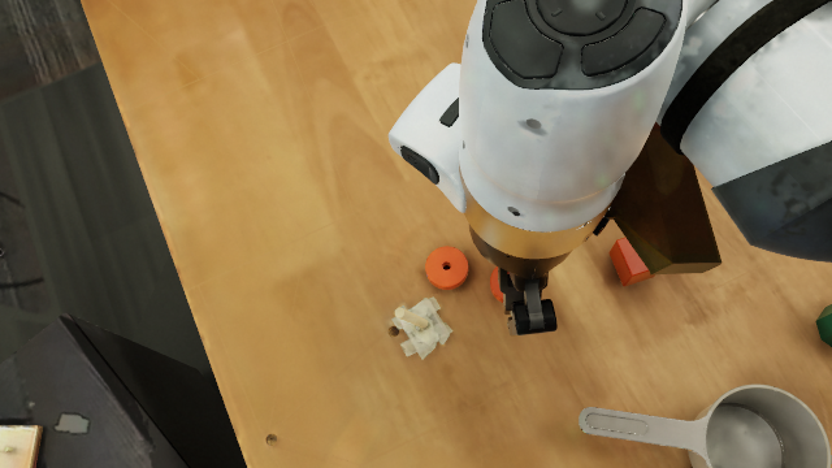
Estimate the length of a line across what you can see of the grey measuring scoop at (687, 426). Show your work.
Physical span ≈ 16.9 cm
Opposite edges: (579, 426), (822, 426)
Apparent span = 822 − 579 = 243 px
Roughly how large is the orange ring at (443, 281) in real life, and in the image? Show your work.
Physical span ≈ 3.9 cm
Opposite edges: (446, 246), (446, 289)
Apparent span = 289 − 246 = 43 px
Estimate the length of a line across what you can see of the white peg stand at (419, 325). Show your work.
Physical span ≈ 4.1 cm
Opposite edges: (411, 308), (432, 350)
Apparent span = √((432 − 411)² + (350 − 308)²) = 47 px
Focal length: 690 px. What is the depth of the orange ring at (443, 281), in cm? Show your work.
Distance from the camera = focal length × physical span / apparent span = 690 × 3.9 / 43 = 62.6 cm
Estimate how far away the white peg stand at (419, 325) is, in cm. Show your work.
Distance from the camera = focal length × physical span / apparent span = 690 × 4.1 / 47 = 60.2 cm
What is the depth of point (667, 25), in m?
0.239
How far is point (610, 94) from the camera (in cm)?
24.2
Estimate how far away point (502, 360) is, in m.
0.574
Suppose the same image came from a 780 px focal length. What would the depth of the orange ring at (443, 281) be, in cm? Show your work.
Distance from the camera = focal length × physical span / apparent span = 780 × 3.9 / 43 = 70.7 cm
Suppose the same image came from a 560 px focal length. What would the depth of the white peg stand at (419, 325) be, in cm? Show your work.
Distance from the camera = focal length × physical span / apparent span = 560 × 4.1 / 47 = 48.9 cm
